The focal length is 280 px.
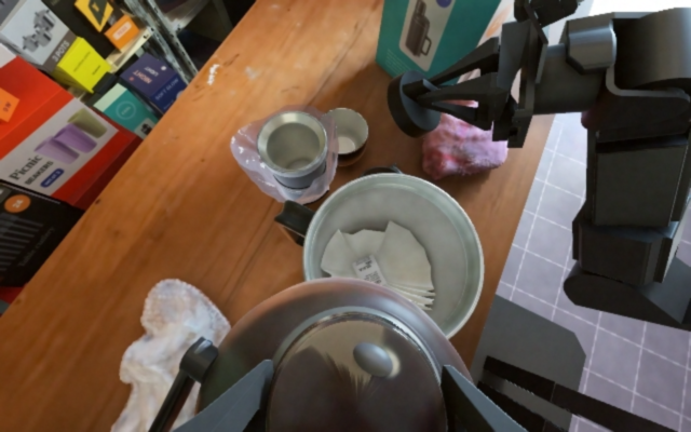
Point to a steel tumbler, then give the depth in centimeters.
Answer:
[280, 156], 33.0 centimeters

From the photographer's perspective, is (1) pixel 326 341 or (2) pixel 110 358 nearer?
(1) pixel 326 341

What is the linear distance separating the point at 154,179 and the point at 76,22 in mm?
1186

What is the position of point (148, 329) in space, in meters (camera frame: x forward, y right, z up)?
(0.340, -0.239, -0.138)

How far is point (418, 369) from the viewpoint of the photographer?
89 millimetres

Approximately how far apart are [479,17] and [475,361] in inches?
44.11

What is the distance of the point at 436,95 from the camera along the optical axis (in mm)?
279

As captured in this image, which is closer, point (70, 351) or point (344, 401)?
point (344, 401)

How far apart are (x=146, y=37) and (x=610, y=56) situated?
1.680 meters

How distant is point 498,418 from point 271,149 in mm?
292

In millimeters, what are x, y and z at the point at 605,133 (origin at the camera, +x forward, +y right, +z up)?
(267, 247, 79)

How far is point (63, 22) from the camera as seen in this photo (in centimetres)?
104.1

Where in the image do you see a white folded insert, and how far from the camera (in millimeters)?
[391,246], 354 millimeters

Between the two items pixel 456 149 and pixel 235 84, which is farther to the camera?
pixel 235 84

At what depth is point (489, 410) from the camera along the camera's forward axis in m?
0.071

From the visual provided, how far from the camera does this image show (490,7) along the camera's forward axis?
0.293 metres

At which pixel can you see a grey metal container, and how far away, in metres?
[349, 215], 0.294 metres

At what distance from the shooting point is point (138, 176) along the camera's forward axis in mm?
429

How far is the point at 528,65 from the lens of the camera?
0.761 ft

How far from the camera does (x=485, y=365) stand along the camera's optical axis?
1.041 metres
